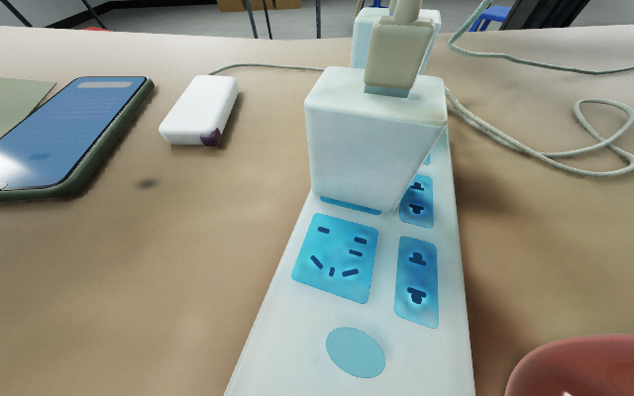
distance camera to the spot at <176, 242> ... 12.0 centimeters
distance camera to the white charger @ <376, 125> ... 5.8 centimeters
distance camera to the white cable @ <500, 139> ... 16.4 centimeters
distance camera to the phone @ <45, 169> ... 13.3 centimeters
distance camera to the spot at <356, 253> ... 8.4 centimeters
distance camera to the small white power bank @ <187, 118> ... 16.5 centimeters
